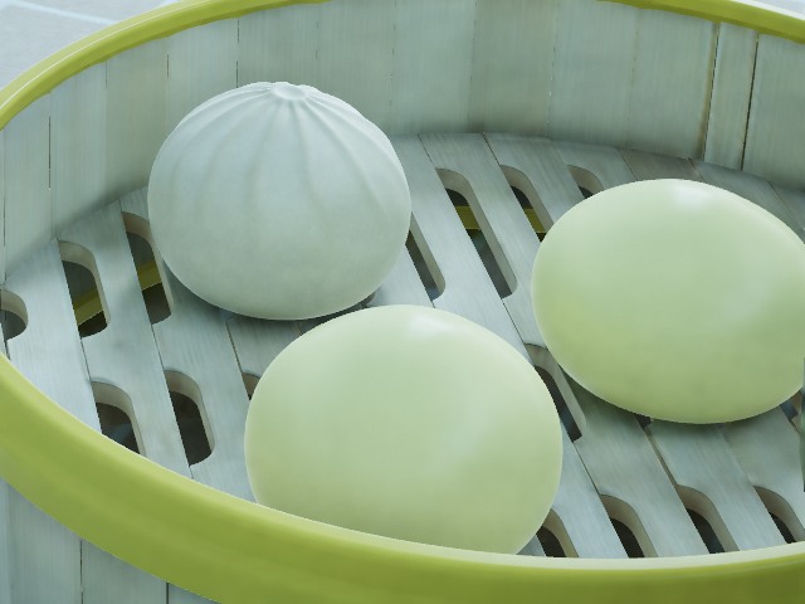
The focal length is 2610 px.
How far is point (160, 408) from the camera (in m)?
0.476
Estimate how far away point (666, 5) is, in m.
0.555
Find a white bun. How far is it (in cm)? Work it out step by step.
Position in the image: (276, 215)
Edge pixels: (147, 200), (411, 200)
Apparent size = 411 - 147 = 264 px
Physical size ≈ 5.1 cm
Distance = focal length × physical size / apparent size = 2610 × 5.1 / 264 = 50.4 cm
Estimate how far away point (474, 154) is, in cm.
56.9
